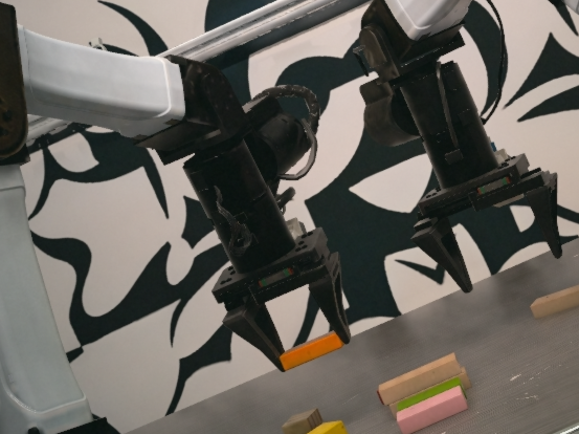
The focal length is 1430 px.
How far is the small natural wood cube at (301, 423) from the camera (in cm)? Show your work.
True size ≈ 4.0 cm
Edge pixels: (282, 430), (321, 417)
Size in pixels = √((321 - 282)² + (430 - 417)²) = 41 px
Distance = focal length × true size / size in pixels = 1430 × 4.0 / 41 = 139.5 cm
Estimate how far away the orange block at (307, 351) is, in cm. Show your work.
True size ≈ 5.8 cm
Edge pixels: (281, 362), (339, 338)
Size in pixels = √((339 - 281)² + (362 - 338)²) = 63 px
Distance = focal length × true size / size in pixels = 1430 × 5.8 / 63 = 131.7 cm
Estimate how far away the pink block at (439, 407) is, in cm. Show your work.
True size ≈ 6.1 cm
Edge pixels: (399, 425), (464, 396)
Size in pixels = √((464 - 399)² + (425 - 396)²) = 71 px
Distance = focal length × true size / size in pixels = 1430 × 6.1 / 71 = 122.9 cm
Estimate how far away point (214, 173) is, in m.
1.230
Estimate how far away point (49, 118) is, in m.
1.751
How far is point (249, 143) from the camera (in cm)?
127.8
